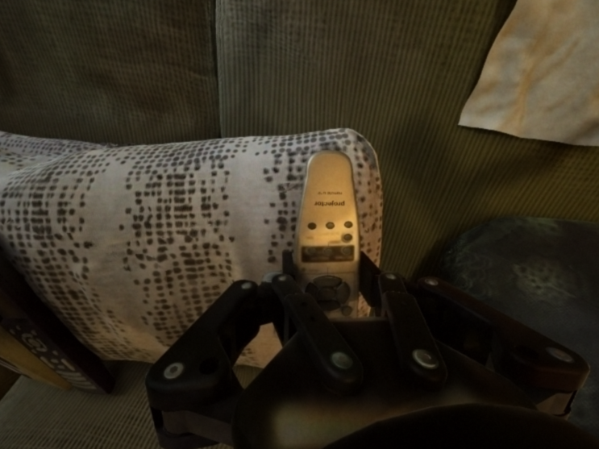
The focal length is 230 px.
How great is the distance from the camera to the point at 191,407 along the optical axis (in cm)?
6.4

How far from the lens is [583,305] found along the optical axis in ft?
0.76

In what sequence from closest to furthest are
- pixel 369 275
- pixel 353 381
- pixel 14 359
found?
pixel 353 381
pixel 369 275
pixel 14 359

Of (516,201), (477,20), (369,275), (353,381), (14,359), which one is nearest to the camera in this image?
(353,381)

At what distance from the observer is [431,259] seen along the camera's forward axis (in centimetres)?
34.9

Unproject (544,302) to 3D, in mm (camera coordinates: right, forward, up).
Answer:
(257, 242, -82)

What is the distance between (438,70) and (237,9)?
22.3 centimetres

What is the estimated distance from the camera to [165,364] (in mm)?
68

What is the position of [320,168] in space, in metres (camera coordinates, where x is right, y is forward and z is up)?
(0.012, 0.136, 0.033)

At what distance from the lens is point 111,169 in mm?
196

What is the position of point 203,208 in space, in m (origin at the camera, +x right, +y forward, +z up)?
(-0.078, 0.186, 0.013)

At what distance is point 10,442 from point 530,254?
619 millimetres

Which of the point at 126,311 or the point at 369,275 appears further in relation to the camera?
the point at 126,311

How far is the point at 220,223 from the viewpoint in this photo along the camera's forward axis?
186mm

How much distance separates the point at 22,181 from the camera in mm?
199

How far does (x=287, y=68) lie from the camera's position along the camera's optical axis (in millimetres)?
257

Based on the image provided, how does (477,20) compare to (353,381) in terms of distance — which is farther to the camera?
(477,20)

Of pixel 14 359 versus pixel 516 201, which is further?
pixel 516 201

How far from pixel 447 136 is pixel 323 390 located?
12.18 inches

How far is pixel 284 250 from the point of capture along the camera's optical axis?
0.19 metres

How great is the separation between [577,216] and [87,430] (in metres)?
0.65

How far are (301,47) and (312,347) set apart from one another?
0.29m

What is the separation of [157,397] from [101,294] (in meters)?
0.19
